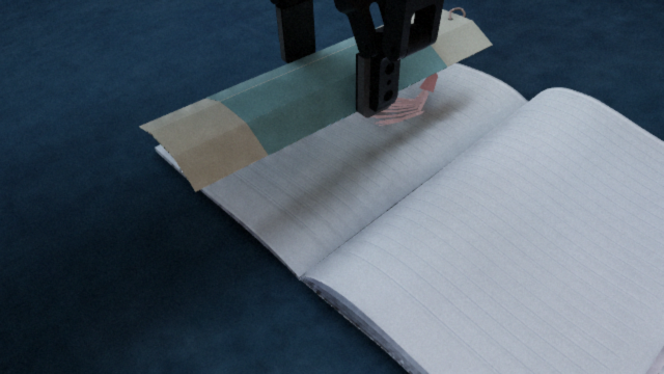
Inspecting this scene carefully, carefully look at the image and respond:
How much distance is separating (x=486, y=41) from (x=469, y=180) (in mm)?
104

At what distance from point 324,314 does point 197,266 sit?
0.075 metres

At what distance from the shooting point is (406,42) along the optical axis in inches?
9.39

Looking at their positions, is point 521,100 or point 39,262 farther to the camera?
point 521,100

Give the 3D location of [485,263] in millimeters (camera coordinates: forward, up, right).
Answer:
(258, -37, 73)

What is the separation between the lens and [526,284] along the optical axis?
25.2 cm

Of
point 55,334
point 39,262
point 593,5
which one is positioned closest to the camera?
point 55,334

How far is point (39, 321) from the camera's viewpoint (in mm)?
265

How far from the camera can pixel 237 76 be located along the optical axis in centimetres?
42.5

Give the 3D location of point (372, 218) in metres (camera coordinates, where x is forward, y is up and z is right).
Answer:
(0.299, -0.018, 0.023)

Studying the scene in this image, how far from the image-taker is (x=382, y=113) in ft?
1.193

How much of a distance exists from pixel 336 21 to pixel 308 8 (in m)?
0.173

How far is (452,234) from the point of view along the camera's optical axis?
268mm

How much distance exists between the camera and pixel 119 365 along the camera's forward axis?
246 mm

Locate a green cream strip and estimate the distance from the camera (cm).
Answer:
[279, 101], 28.6 cm

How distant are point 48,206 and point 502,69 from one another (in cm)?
33.2

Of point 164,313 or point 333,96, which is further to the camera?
point 333,96

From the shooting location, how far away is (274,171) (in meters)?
0.329
